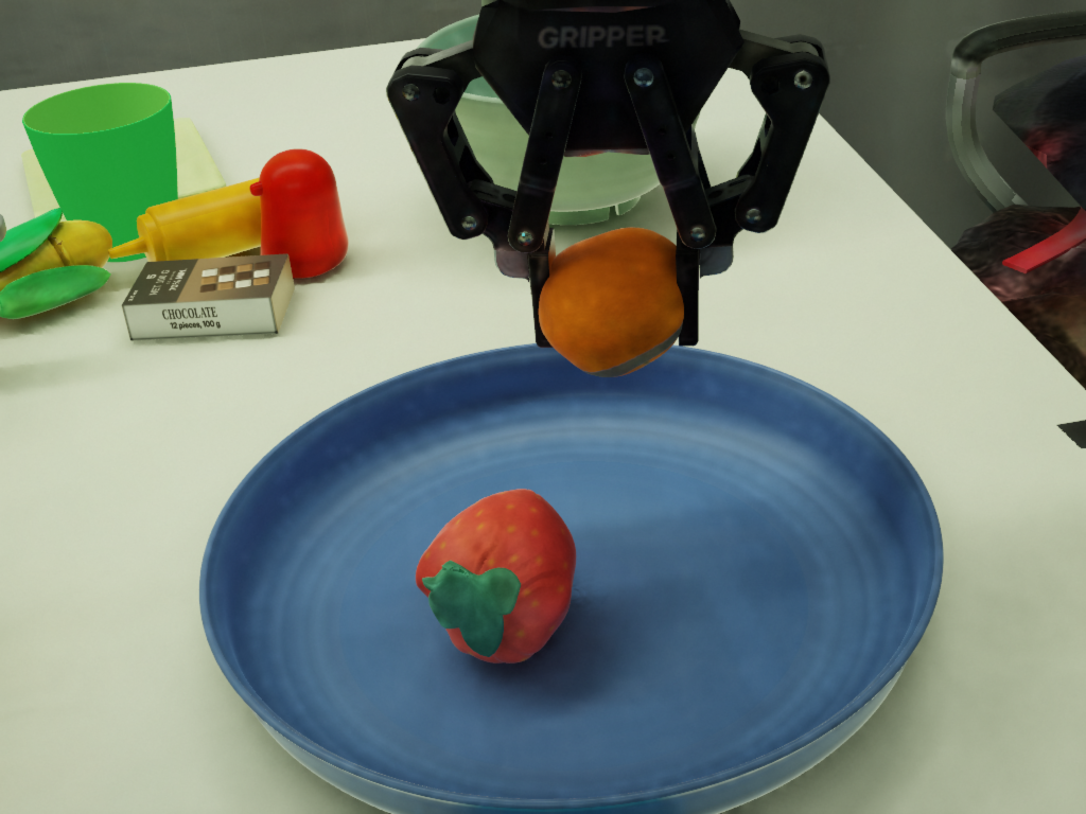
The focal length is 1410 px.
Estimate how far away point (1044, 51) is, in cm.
142.6
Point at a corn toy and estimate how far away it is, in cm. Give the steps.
Location: (37, 250)
Edge pixels: (32, 219), (66, 302)
Apparent span = sqrt((66 - 32)^2 + (302 - 219)^2) = 90 px
True span ≈ 4.5 cm
Distance from the camera = focal length * true span / apparent span = 1410 * 4.5 / 90 = 70.5 cm
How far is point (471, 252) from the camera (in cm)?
75.0
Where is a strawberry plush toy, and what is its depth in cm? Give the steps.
Location: (496, 594)
Edge pixels: (439, 622), (571, 534)
Apparent span = sqrt((571 - 439)^2 + (622 - 534)^2) = 159 px
True span ≈ 5.2 cm
Distance from the camera = focal length * true span / apparent span = 1410 * 5.2 / 159 = 46.1 cm
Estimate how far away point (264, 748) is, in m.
0.46
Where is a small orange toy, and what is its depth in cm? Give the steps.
Location: (612, 295)
Edge pixels: (538, 312), (681, 294)
Apparent span = sqrt((681 - 538)^2 + (312 - 294)^2) = 144 px
True span ≈ 4.8 cm
Distance from the camera = focal length * true span / apparent span = 1410 * 4.8 / 144 = 47.0 cm
